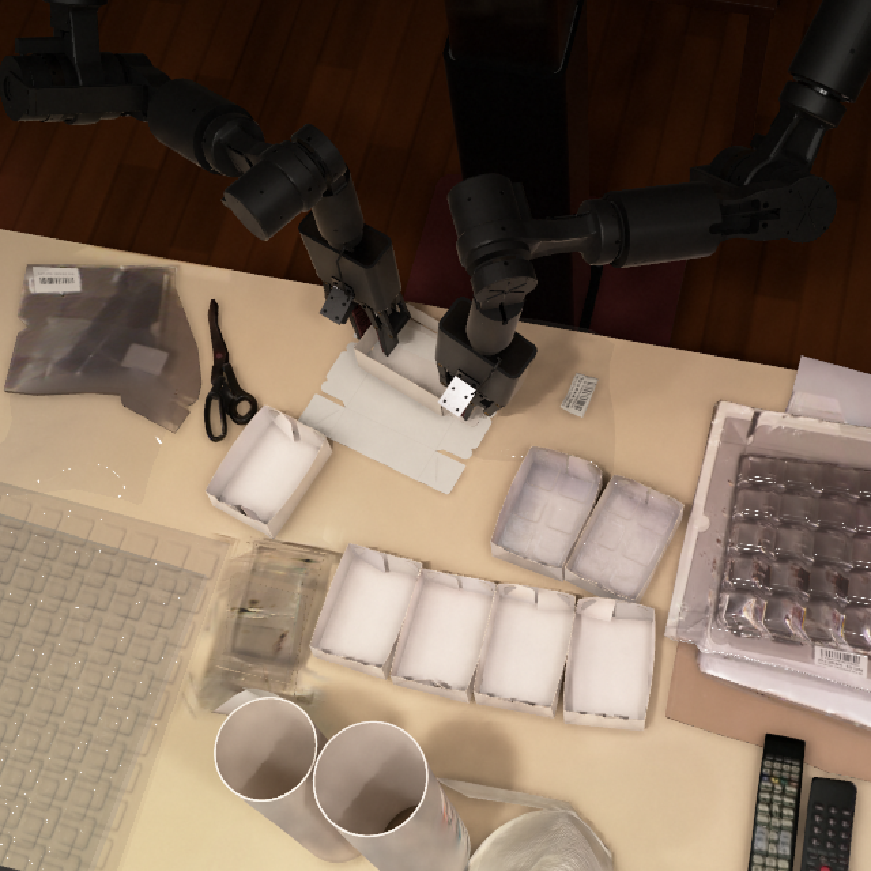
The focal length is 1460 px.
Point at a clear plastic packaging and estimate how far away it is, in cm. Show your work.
Pixel: (272, 633)
Endpoints: (225, 630), (300, 642)
Apparent size = √((300 − 225)² + (642 − 630)²) = 76 px
Physical size ≈ 7.9 cm
Distance from the camera = focal length × physical size / apparent size = 1460 × 7.9 / 76 = 151.8 cm
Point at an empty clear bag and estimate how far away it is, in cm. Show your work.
Pixel: (95, 437)
Endpoints: (9, 427), (163, 437)
Apparent size = √((163 − 9)² + (437 − 427)²) = 154 px
Physical size ≈ 18.1 cm
Distance from the camera = focal length × physical size / apparent size = 1460 × 18.1 / 154 = 171.6 cm
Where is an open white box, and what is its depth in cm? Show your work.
Pixel: (466, 604)
Endpoints: (428, 692), (457, 575)
Apparent size = √((457 − 428)² + (692 − 575)²) = 121 px
Physical size ≈ 12.5 cm
Distance from the camera = focal length × physical size / apparent size = 1460 × 12.5 / 121 = 150.8 cm
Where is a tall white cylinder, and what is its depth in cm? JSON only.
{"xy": [384, 762], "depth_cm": 129.0}
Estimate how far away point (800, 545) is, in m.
1.533
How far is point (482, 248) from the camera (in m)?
1.280
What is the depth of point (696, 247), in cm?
135.0
